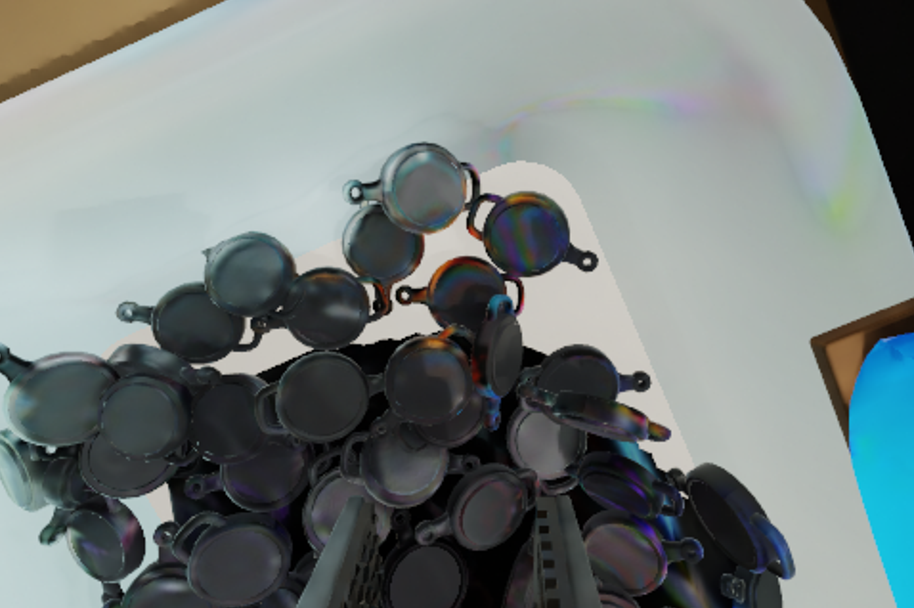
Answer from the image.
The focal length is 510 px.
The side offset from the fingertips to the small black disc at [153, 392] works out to 0.089m to the left.
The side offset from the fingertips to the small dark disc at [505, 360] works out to 0.011m to the right.
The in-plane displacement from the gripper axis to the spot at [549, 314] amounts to 0.026m to the right and 0.025m up.
